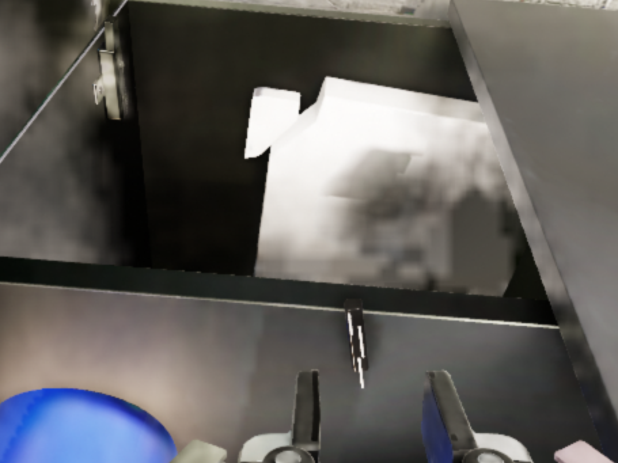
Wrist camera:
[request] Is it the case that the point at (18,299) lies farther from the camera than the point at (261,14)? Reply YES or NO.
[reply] NO
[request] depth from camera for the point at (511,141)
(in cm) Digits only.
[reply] 38.8
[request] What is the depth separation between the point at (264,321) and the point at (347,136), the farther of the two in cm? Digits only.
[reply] 29.8
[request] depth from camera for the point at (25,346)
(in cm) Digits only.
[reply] 33.3
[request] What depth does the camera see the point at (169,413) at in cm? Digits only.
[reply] 36.1
